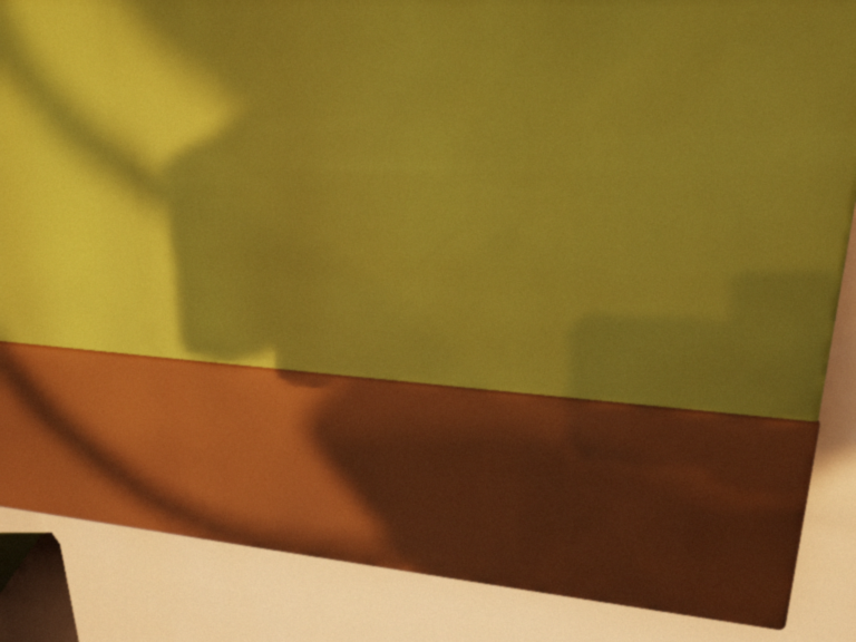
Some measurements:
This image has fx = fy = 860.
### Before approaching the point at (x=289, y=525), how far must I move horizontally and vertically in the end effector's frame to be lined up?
Go 1.3 inches left and 1.2 inches down.

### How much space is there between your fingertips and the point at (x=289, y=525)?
2.8 inches in a straight line.

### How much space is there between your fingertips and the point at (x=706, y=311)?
1.9 inches in a straight line.

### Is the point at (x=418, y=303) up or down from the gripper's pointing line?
It's up.

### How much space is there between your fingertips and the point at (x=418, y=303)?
1.9 inches in a straight line.

